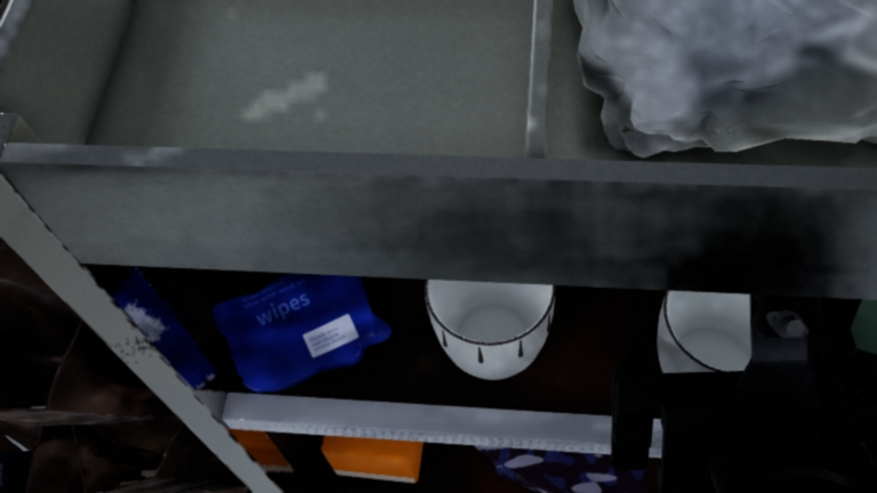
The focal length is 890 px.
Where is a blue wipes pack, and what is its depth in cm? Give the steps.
Location: (324, 309)
Edges: (232, 357), (367, 299)
Span in pixels = sqrt((367 - 232)^2 + (357 - 299)^2) = 147 px
Real span: about 9.8 cm
Depth = focal length * real span / span in pixels = 890 * 9.8 / 147 = 59.3 cm
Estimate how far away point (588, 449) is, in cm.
57.5
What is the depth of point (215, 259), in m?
0.391
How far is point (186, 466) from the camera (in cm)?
74.2
